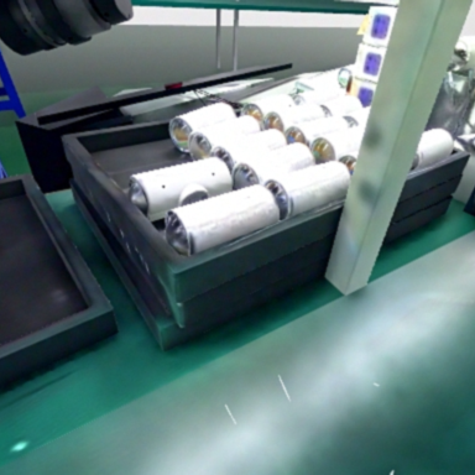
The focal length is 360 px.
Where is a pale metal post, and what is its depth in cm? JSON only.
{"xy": [398, 132], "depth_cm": 32.6}
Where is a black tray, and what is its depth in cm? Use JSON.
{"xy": [149, 142], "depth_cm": 57.0}
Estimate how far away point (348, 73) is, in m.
1.02
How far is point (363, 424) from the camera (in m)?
0.33
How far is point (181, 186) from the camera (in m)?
0.39
